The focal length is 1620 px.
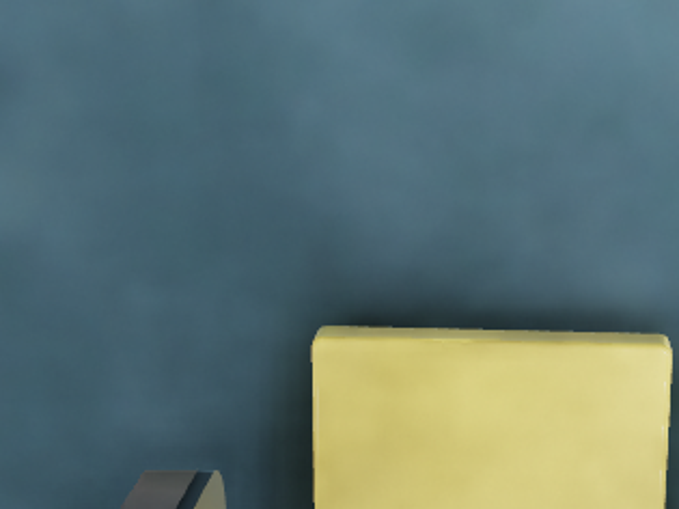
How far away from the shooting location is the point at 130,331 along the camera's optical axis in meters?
0.167

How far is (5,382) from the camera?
170 mm

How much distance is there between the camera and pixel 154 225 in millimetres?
164

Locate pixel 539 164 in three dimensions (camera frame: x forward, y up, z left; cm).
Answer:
(15.8, 0.9, -2.0)

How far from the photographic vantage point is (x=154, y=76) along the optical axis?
0.161 meters

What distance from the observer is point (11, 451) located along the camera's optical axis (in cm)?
17.2

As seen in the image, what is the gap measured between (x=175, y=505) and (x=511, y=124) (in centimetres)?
4.9

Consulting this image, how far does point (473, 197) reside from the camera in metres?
0.160

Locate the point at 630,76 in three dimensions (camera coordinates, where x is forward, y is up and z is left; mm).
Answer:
(155, 17, -28)

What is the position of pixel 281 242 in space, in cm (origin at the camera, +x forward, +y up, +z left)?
(16.3, 0.1, 0.6)

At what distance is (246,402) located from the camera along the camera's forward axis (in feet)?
0.550

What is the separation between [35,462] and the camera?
17.2cm

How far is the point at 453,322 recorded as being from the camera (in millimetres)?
163
